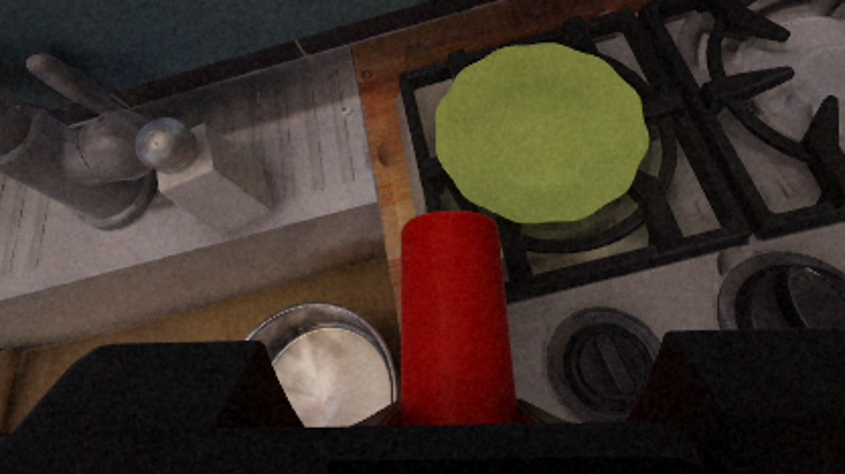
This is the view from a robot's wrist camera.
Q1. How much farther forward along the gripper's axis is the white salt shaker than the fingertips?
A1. 4.1 inches

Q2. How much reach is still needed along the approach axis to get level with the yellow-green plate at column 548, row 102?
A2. 5.1 inches

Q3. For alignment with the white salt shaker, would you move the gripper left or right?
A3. left

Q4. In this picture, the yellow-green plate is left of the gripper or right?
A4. right

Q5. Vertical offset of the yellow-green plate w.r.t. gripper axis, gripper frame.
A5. 2.4 inches up

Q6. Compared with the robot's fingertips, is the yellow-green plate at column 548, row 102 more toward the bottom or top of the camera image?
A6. top

